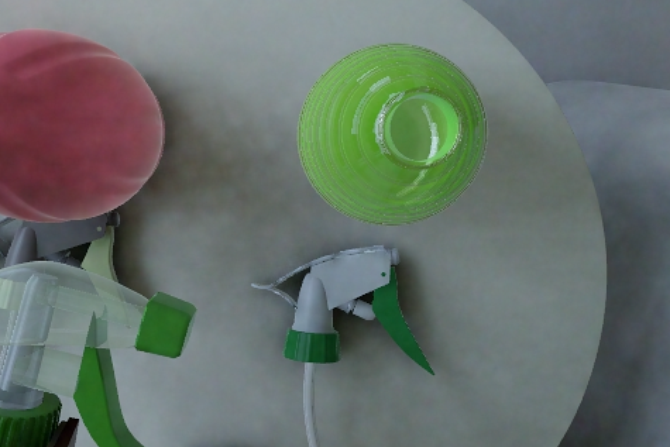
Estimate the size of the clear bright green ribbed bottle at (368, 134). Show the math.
Actual size ≈ 7.7 cm
Edge pixels: (297, 134), (488, 134)
Size in the image = 488 − 297 = 191 px
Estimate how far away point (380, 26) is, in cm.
29.5
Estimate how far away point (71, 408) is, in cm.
32.7
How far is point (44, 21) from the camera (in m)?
0.303
